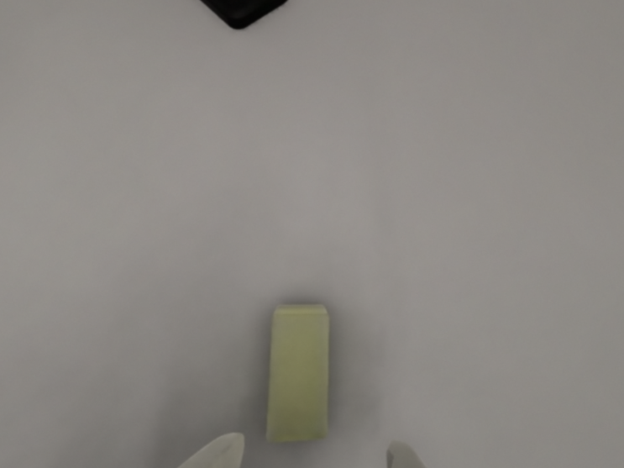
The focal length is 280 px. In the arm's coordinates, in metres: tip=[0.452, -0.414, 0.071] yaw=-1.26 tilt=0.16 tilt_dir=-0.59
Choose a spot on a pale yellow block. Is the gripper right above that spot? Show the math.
Pale yellow block: pixel (291, 384)
Where the gripper would land: (296, 415)
Offset right in the picture: about -0.001 m
Offset up in the picture: about 0.010 m
Picture right, in the arm's axes = (cos(yaw), sin(yaw)) = (cos(-1.26), sin(-1.26)) = (0.306, -0.952)
Picture up, in the arm's axes = (-sin(yaw), cos(yaw)) = (0.952, 0.306)
Move = offset right * picture right + offset up * picture up = -0.001 * (0.306, -0.952) + 0.010 * (0.952, 0.306) = (0.009, 0.004) m
New position = tip + move = (0.452, -0.414) + (0.009, 0.004) = (0.461, -0.410) m
Length of the move = sqrt(0.009^2 + 0.004^2) = 0.010 m
Lined up (within 0.02 m)? 0.010 < 0.02, so yes
